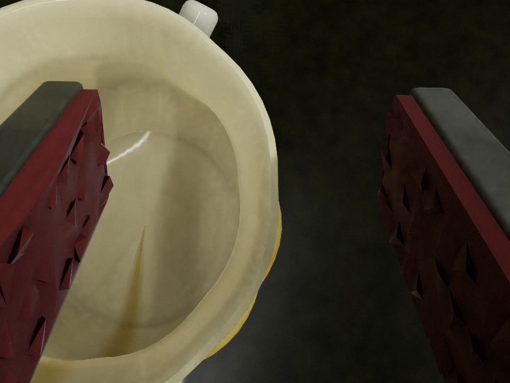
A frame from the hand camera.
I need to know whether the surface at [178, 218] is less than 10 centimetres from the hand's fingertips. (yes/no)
Yes.
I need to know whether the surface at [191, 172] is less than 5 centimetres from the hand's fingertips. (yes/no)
No.
